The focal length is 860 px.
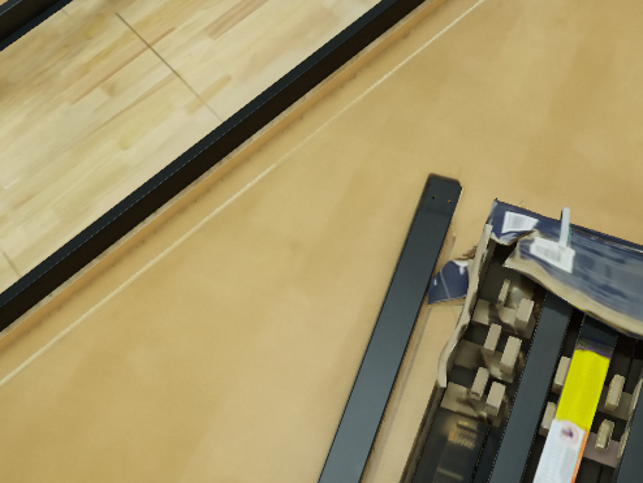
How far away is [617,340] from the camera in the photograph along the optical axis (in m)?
1.295

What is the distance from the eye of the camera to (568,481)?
117.5cm

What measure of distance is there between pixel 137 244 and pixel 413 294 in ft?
1.639

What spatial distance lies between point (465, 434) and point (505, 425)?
2.35 inches

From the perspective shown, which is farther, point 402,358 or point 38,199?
point 38,199

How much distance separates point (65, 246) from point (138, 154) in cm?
23.5

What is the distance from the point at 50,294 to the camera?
4.808 feet

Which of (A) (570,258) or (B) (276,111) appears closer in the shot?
(A) (570,258)

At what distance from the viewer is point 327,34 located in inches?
64.17

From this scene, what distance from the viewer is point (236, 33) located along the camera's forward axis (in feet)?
5.447

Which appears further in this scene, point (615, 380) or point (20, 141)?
point (20, 141)

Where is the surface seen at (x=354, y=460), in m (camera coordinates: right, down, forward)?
(0.049, 0.326, 1.294)

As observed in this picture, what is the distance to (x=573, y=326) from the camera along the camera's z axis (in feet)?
4.305

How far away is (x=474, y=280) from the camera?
4.282 ft

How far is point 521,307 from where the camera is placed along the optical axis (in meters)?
1.287

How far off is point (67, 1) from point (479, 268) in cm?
103.4

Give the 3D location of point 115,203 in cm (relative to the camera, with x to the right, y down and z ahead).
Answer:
(-36.9, -6.8, 152.8)
